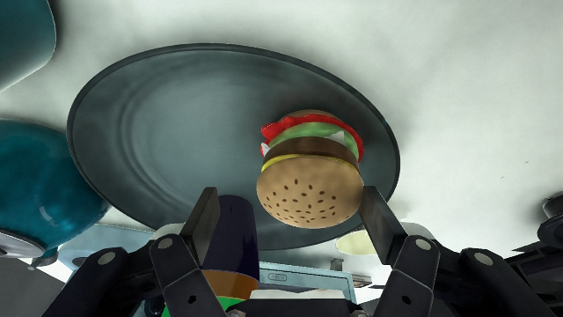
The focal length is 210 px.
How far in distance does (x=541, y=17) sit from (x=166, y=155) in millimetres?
266

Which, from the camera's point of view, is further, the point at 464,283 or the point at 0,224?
the point at 0,224

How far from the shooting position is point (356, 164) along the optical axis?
129 millimetres

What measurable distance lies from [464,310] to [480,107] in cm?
14.4

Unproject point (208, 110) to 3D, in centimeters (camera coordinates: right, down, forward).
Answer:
(-5.4, -3.5, 15.3)

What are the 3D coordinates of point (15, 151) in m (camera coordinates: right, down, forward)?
(-0.194, -0.005, 0.152)

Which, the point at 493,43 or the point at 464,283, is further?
the point at 493,43

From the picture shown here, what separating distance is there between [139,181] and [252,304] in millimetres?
195

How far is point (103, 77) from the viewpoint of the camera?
102 millimetres

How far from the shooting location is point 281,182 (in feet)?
0.377

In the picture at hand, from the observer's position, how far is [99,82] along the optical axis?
4.17 inches

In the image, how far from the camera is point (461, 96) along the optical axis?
5.85 inches

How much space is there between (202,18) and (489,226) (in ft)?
1.378

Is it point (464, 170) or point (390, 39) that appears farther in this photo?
point (464, 170)

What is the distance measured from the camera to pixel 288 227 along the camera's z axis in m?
0.273

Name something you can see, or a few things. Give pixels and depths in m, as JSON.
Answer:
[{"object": "toy hamburger", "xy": [298, 153], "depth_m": 0.119}]

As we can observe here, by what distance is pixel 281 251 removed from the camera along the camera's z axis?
37.8 centimetres

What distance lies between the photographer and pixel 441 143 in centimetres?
18.1
